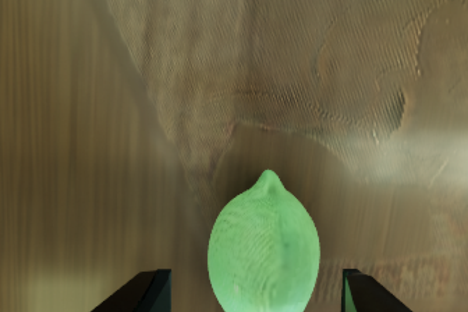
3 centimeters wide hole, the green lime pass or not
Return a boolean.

false

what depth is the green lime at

It's about 11.8 centimeters away.

